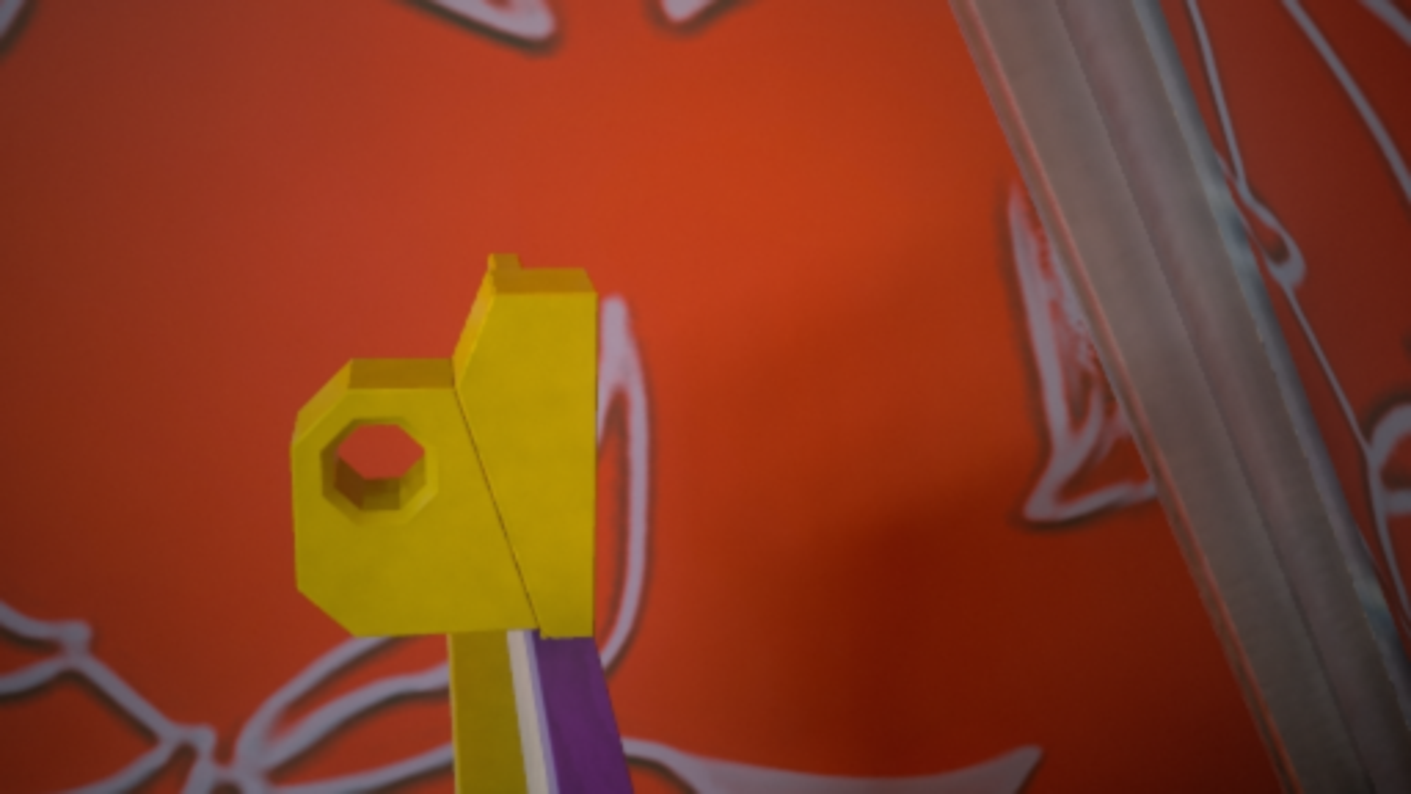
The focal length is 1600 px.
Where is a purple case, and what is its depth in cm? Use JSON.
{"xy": [500, 461], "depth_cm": 17.1}
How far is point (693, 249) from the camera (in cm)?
37.1
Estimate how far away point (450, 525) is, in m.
0.172
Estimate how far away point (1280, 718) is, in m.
0.386
